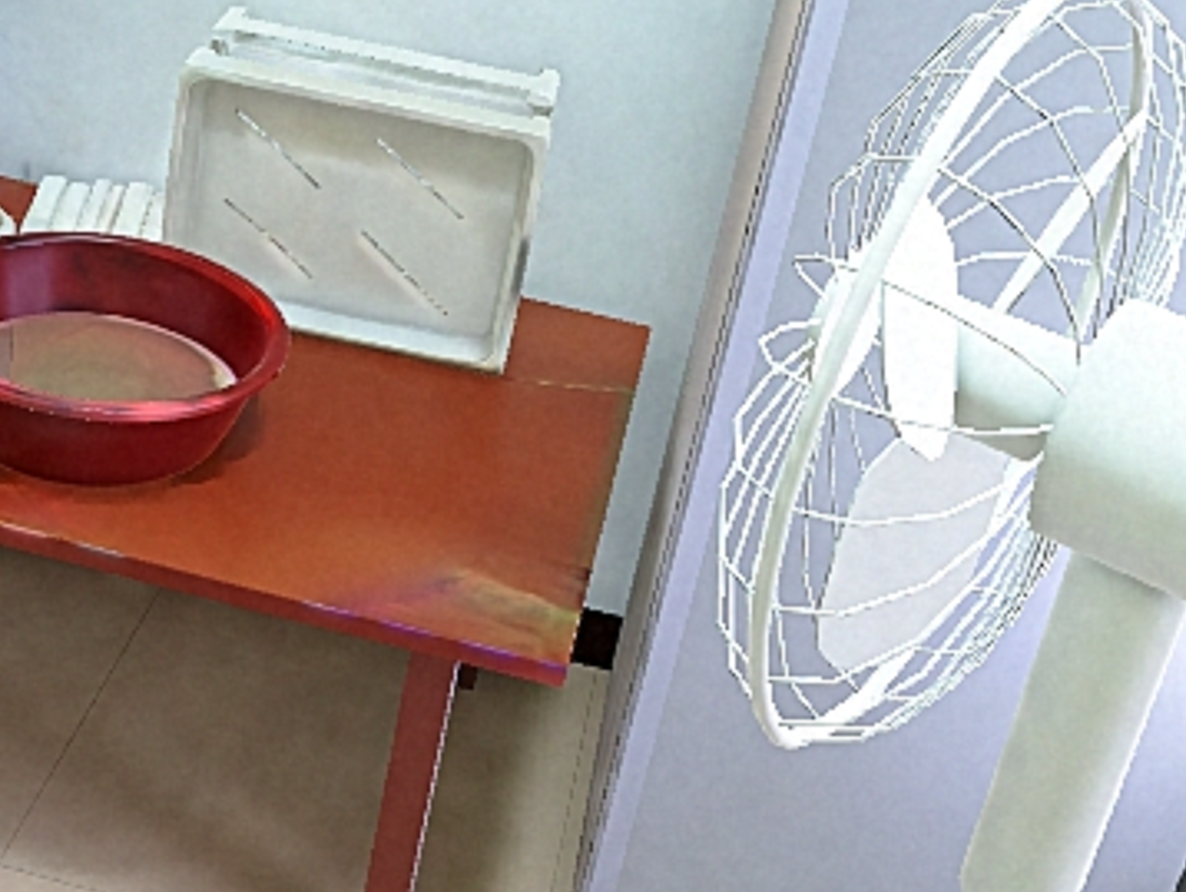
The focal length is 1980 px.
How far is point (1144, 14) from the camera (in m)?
1.009
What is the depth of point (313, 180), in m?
2.280
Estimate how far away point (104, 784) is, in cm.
224.9
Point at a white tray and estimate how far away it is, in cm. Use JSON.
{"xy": [313, 117], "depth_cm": 215.3}
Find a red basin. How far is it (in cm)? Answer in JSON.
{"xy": [4, 323], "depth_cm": 205.5}
